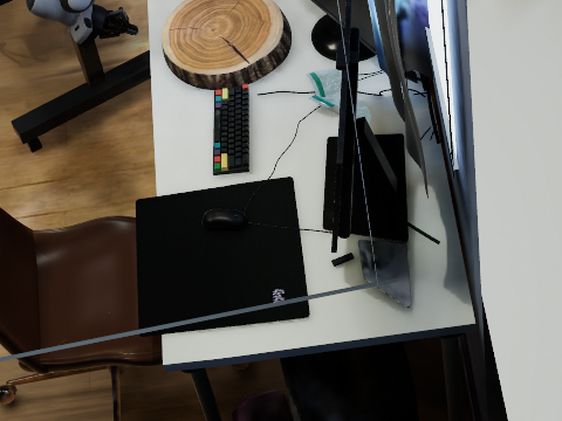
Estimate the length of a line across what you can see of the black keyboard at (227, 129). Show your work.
Physical span: about 10.1 cm
Opposite edges: (213, 129), (249, 129)
Span in the image = 249 - 213 = 36 px
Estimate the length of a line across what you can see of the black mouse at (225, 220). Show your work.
Physical span: about 11.3 cm
Opposite edges: (202, 220), (247, 220)
Span in the image = 247 - 202 = 45 px
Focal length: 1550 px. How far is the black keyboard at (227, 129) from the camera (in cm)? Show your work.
Distance = focal length * physical span / span in the image = 1550 * 10.1 / 36 = 434.9 cm
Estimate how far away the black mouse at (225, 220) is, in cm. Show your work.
Distance = focal length * physical span / span in the image = 1550 * 11.3 / 45 = 389.2 cm
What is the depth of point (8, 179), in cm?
521.1
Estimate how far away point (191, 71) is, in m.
4.243
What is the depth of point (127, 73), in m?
5.212
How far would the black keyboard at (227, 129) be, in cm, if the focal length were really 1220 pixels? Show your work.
Distance = focal length * physical span / span in the image = 1220 * 10.1 / 36 = 342.3 cm
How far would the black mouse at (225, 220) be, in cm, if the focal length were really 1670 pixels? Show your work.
Distance = focal length * physical span / span in the image = 1670 * 11.3 / 45 = 419.4 cm
